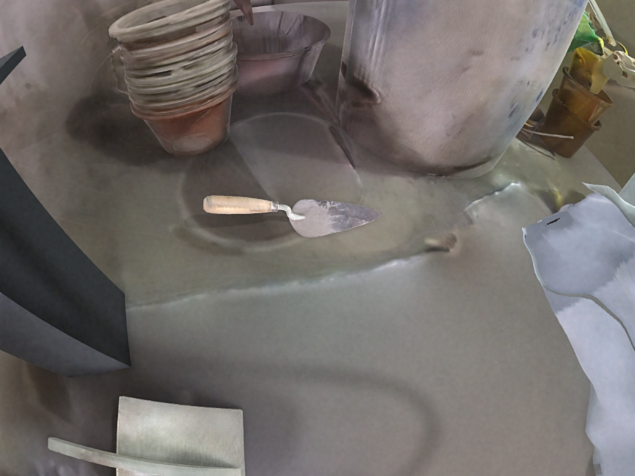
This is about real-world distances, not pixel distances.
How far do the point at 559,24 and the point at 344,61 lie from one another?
0.471m

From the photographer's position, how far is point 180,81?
0.480 meters

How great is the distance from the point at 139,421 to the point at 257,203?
0.406 m

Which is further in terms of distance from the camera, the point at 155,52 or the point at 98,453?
the point at 155,52

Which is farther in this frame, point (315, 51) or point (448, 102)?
point (315, 51)

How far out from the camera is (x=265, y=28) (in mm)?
898

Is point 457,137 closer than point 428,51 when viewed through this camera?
No

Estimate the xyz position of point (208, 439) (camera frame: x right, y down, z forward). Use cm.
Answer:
(-15.5, 28.5, 36.4)

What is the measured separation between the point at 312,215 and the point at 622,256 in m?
0.524

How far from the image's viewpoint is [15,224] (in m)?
0.215

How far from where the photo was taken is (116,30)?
1.312 feet

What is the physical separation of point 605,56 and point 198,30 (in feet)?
3.526

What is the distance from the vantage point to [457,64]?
431 mm

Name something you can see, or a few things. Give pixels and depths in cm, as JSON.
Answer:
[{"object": "nested bucket", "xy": [178, 33], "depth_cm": 42.2}, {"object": "beige plastering hawk", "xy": [144, 427], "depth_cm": 34.4}, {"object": "trowel", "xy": [311, 215], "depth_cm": 60.4}]

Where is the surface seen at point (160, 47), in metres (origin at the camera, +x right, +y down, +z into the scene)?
(-0.270, -0.328, 0.424)

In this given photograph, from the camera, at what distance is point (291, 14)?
86.3cm

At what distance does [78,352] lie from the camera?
31.7 cm

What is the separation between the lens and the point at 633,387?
25.9cm
